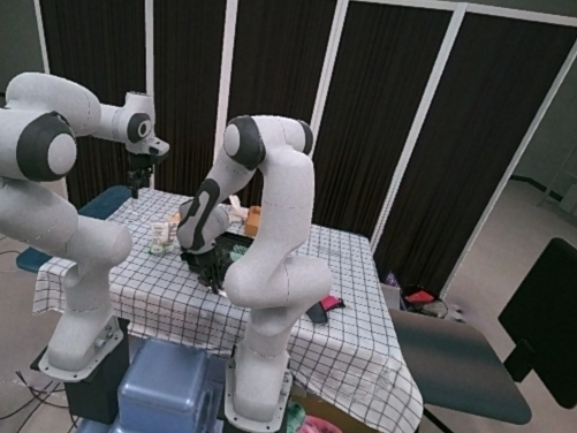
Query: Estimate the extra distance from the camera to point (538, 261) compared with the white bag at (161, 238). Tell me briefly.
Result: Approximately 0.8 ft.
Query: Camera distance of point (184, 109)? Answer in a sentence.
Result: The depth is 5.6 ft.
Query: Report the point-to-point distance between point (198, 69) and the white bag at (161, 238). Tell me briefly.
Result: Around 3.1 ft.
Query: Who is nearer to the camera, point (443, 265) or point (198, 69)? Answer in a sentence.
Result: It's point (198, 69).
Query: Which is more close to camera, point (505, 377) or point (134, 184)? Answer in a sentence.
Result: It looks like point (134, 184) is nearer.
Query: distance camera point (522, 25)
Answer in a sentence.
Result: I'd say 4.8 ft.
